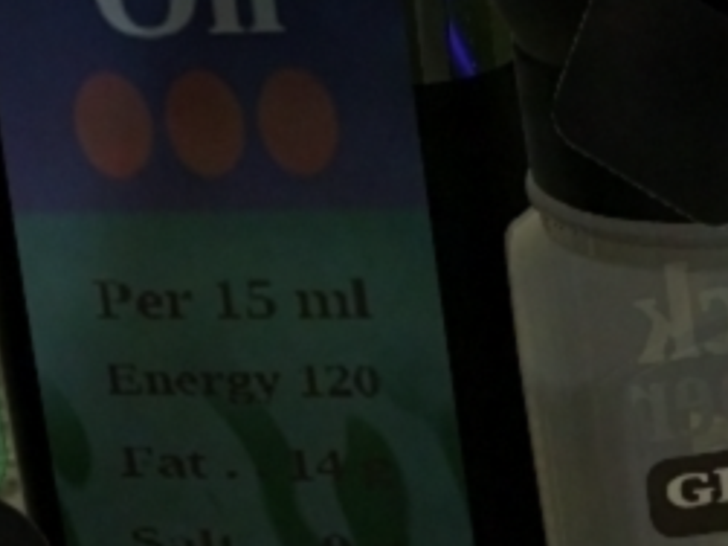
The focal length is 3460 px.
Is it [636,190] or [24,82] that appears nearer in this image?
[636,190]

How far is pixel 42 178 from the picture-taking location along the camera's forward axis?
1.376 feet

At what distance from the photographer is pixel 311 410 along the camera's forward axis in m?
0.418

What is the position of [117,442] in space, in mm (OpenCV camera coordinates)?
(-30, 21, 429)

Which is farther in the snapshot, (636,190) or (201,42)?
(201,42)

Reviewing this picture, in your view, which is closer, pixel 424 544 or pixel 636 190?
pixel 636 190

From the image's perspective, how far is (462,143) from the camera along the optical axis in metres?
0.402

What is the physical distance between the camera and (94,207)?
1.373 ft

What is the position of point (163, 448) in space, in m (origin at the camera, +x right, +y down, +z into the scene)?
(-0.025, 0.022, 0.427)

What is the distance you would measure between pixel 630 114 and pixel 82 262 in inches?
4.64

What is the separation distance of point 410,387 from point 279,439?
0.019 metres

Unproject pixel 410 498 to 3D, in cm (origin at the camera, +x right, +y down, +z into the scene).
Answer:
(0.6, 2.7, 41.8)

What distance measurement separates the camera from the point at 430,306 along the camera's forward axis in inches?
16.07

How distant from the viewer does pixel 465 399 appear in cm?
41.2

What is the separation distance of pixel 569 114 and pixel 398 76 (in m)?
0.077

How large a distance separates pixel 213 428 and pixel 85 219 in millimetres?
30

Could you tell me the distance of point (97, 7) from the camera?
409mm

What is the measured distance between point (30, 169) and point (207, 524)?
0.049 metres

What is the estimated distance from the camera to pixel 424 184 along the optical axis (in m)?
0.403

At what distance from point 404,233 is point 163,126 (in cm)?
3.2

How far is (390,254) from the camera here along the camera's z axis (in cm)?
40.7
